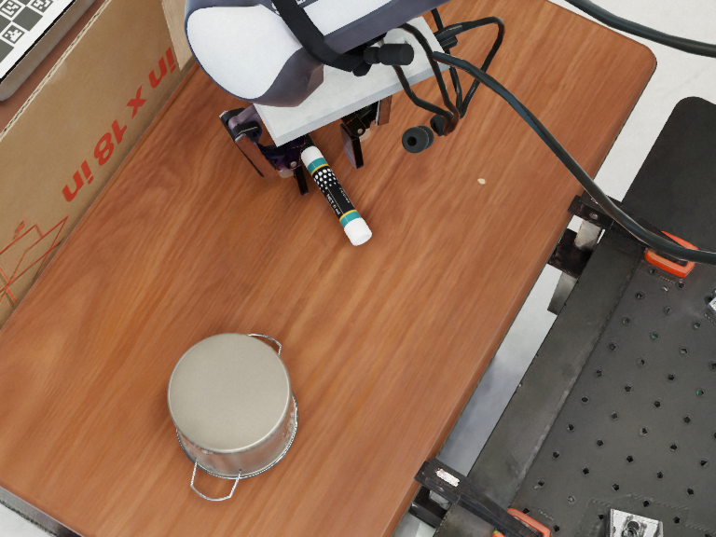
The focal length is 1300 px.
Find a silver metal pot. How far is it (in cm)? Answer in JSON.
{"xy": [240, 413], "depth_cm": 93.2}
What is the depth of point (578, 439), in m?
1.003
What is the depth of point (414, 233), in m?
1.064
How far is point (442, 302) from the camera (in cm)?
104.0
